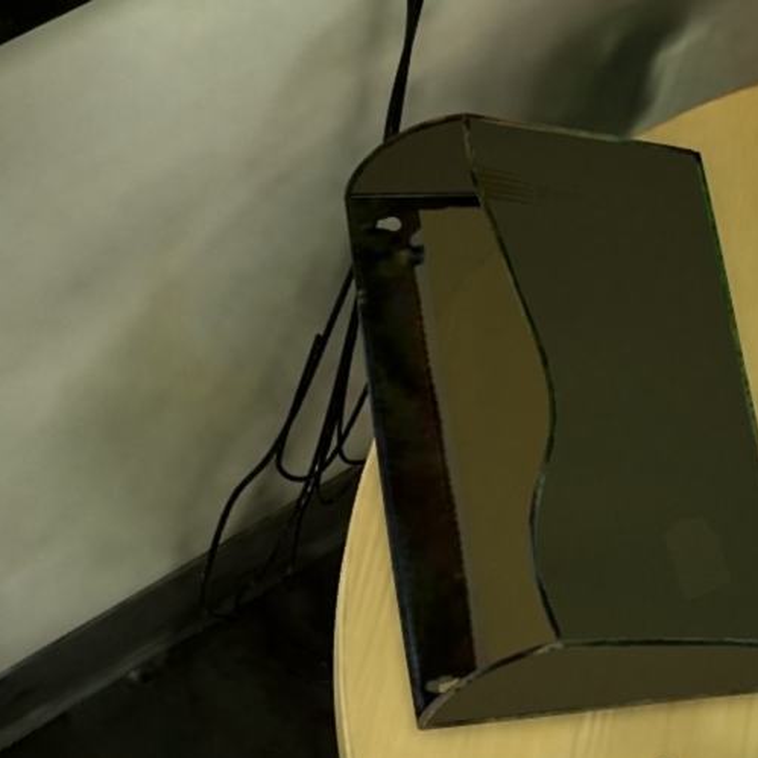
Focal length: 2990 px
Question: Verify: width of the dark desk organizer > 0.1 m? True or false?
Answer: True

